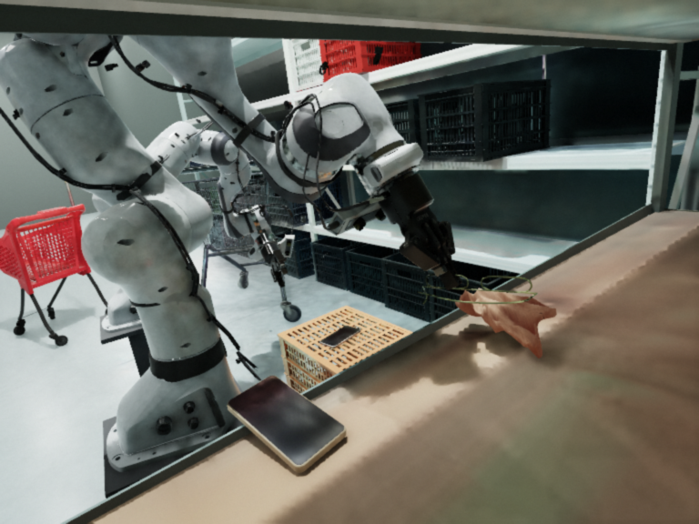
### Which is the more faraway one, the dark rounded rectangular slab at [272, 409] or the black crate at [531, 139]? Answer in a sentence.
The black crate is further.

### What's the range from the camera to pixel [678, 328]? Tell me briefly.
63 cm, roughly.

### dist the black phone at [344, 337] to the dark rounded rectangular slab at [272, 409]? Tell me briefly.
Approximately 95 cm.

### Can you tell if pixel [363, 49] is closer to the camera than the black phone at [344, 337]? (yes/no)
no

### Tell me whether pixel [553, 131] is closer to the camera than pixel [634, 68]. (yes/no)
no

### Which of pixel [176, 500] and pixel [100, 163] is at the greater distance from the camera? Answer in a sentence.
Pixel [100, 163] is farther.

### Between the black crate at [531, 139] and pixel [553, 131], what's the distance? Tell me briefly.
Roughly 27 cm in a straight line.

